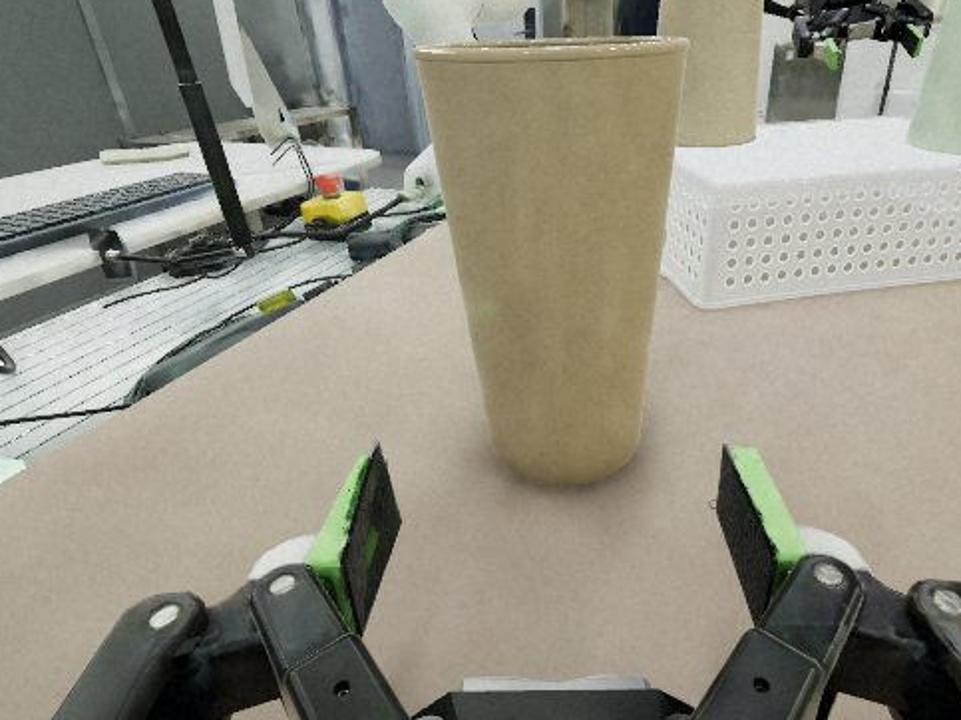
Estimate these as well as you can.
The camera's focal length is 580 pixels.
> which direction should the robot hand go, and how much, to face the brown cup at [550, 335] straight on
3mm left; 18mm up
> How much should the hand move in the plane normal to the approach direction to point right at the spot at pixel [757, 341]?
113mm right; 43mm down
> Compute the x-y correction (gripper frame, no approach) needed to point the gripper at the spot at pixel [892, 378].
169mm right; 45mm down
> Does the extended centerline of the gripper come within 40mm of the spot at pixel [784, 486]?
no
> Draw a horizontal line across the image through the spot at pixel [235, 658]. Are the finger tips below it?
no
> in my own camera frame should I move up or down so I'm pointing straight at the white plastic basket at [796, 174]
up
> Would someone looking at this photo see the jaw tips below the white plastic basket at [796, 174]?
yes
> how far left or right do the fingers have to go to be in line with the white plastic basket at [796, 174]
149mm right
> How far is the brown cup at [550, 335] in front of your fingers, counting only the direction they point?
41mm
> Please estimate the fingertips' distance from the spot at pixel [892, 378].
214mm
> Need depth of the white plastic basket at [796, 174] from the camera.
366mm
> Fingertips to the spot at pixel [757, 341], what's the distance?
206mm
